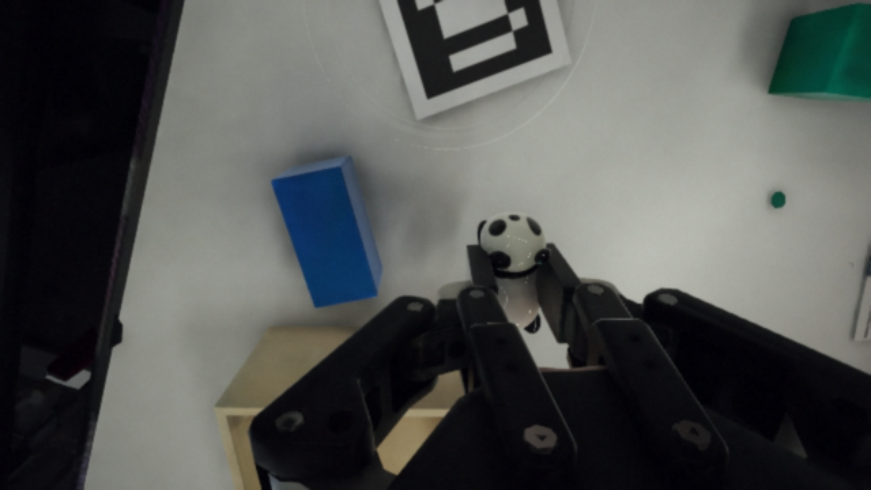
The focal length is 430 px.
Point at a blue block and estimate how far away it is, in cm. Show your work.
Position in the image: (331, 241)
Endpoints: (309, 163), (348, 301)
Size in pixels = sqrt((348 - 309)^2 + (301 - 163)^2) = 143 px
Actual size: about 6.3 cm
Depth = focal length * actual size / size in pixels = 430 * 6.3 / 143 = 18.9 cm
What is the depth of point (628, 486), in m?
0.070
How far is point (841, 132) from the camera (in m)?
0.199
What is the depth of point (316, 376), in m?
0.095
